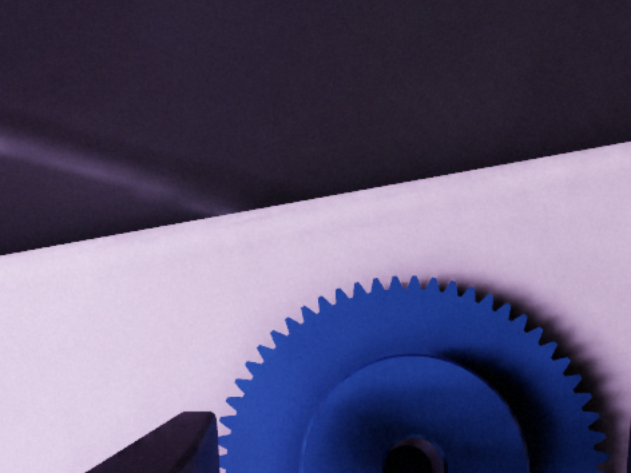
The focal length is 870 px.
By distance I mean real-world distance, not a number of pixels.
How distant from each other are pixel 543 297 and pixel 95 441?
3.20 inches

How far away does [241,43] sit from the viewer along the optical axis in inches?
6.94

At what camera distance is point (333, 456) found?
4.94 inches

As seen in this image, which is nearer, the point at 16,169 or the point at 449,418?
the point at 449,418

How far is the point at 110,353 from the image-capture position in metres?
0.153

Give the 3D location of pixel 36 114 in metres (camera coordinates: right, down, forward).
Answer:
(-0.055, -0.024, 0.174)

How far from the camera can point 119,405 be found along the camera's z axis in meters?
0.150

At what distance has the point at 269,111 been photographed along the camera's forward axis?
0.172 metres

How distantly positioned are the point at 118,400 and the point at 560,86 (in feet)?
0.338

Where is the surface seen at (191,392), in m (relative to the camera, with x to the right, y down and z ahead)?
(-0.021, 0.027, 0.150)

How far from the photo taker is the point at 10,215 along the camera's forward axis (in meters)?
0.168

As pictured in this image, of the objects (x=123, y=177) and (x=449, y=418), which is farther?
(x=123, y=177)

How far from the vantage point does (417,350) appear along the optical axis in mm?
140

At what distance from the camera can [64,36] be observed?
7.03 inches

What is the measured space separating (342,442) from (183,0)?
0.329 feet

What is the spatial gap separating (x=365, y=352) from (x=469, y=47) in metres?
0.070

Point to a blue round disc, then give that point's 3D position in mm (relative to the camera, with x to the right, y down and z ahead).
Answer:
[515, 394], at (32, 25, 137)

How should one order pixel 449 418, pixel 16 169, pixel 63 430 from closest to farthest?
pixel 449 418 < pixel 63 430 < pixel 16 169
